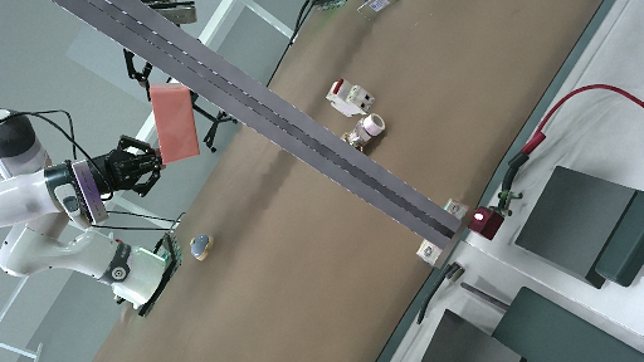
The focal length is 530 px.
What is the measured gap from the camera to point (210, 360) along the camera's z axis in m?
0.98

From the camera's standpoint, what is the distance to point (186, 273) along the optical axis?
136.8 cm

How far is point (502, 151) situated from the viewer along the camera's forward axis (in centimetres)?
62.0

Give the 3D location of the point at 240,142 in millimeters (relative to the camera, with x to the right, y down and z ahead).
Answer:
(-245, -116, 1596)

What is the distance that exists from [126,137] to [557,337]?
0.83 metres

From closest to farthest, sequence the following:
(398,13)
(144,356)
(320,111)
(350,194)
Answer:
(350,194) → (398,13) → (320,111) → (144,356)

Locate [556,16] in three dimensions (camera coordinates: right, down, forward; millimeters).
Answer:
(298, -209, 672)

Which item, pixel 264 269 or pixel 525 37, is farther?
pixel 264 269

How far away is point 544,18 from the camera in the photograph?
692 millimetres

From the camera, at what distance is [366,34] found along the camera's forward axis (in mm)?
1196

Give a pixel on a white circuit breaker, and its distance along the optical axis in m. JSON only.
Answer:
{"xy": [344, 99], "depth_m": 0.973}

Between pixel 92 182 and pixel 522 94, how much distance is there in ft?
2.35

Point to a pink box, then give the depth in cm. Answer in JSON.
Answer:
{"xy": [179, 135], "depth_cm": 99.3}

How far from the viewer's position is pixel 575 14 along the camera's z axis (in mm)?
643

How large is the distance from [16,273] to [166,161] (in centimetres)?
63.5

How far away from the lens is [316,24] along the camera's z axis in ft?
5.21

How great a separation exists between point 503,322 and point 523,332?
2.5cm

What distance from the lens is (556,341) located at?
43.9 cm

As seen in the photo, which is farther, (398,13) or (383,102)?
(398,13)
